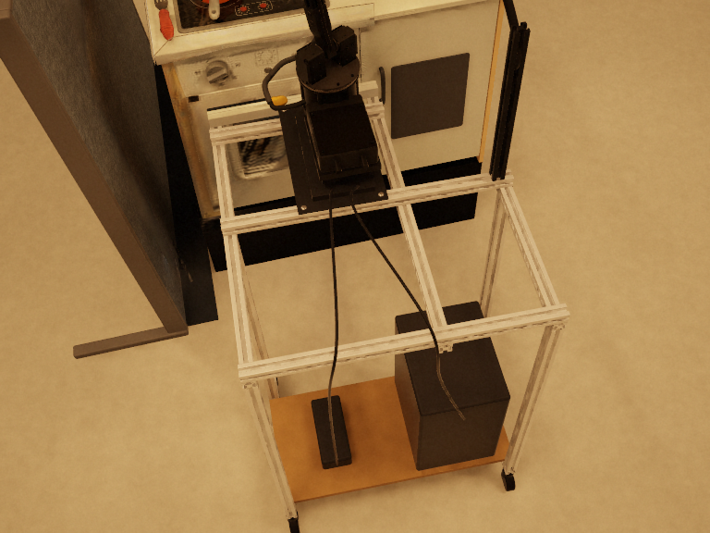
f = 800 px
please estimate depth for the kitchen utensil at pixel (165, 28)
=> 142 cm.
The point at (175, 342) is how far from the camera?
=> 185 cm.
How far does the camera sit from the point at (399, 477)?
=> 157 cm.
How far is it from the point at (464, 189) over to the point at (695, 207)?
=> 103 cm.
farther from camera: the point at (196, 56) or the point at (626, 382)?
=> The point at (626, 382).
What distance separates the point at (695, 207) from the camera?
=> 202 cm.
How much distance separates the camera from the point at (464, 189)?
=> 126 cm.
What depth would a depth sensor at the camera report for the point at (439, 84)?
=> 162 cm.
